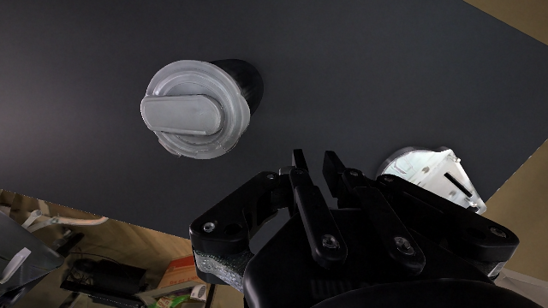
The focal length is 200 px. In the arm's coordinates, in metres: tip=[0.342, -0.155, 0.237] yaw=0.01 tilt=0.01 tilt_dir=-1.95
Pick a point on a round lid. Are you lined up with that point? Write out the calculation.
Round lid: at (210, 112)
Spot straight below the gripper: (290, 105)
Error right in the image ~ -0.087 m
Error up in the image ~ 0.035 m, after correcting for the viewing angle (in raw pixels, the point is below the landing spot)
Image right, in the arm's axes = (cos(yaw), sin(yaw)) = (cos(0.01), sin(0.01)) = (1.000, 0.010)
Image up, in the arm's axes = (-sin(yaw), cos(yaw)) = (-0.010, 1.000)
Move = error right * image right + error up * image up = -0.087 * (1.000, 0.010) + 0.035 * (-0.010, 1.000) = (-0.087, 0.034) m
Goal = tip + move = (0.342, -0.155) + (-0.087, 0.034) = (0.255, -0.121) m
Distance to move = sqrt((-0.087)**2 + 0.034**2) = 0.093 m
Lined up (within 0.02 m)? 0.093 >= 0.02, so no
